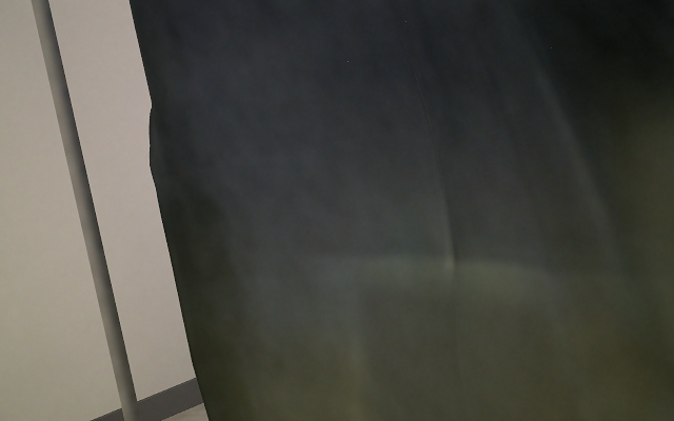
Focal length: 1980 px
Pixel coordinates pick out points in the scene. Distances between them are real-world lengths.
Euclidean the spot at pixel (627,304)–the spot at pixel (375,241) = 0.44 m
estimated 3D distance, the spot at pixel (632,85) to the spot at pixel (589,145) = 0.08 m
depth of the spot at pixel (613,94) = 2.15 m
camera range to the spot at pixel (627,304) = 2.16 m
